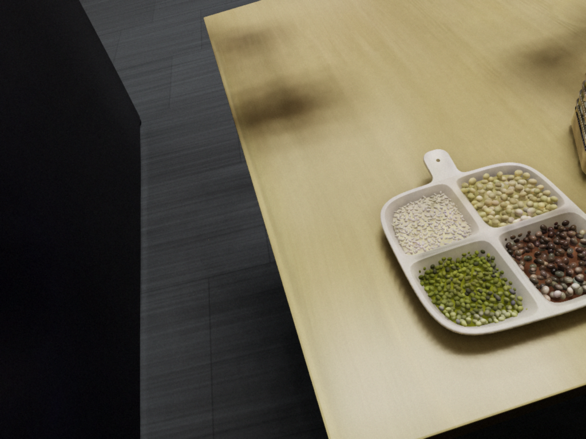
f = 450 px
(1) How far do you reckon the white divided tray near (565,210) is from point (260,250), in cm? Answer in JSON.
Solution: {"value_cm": 109.1}
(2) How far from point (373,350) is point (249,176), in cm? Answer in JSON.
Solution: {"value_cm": 134.2}
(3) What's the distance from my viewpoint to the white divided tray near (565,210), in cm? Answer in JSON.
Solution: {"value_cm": 38.8}
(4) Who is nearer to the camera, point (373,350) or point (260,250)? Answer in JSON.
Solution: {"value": "point (373,350)"}
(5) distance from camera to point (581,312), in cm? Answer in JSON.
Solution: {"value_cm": 34.8}
